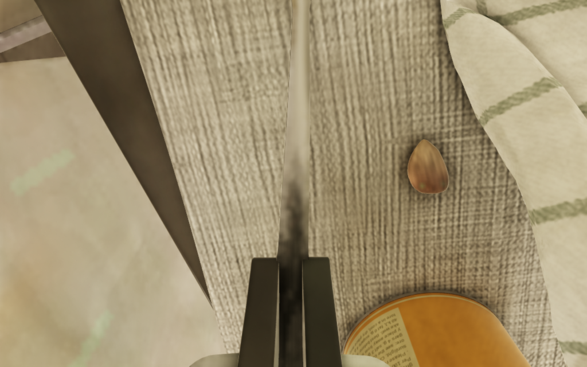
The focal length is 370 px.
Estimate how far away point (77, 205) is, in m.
0.287
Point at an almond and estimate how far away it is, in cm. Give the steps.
Pixel: (422, 178)
Opposite edges: (416, 145), (435, 193)
Apparent size = √((435 - 416)² + (193 - 145)²) = 52 px
True size ≈ 2.2 cm
Depth = focal length · true size / apparent size = 370 · 2.2 / 52 = 15.7 cm
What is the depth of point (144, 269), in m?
0.346
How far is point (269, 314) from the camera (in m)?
0.083
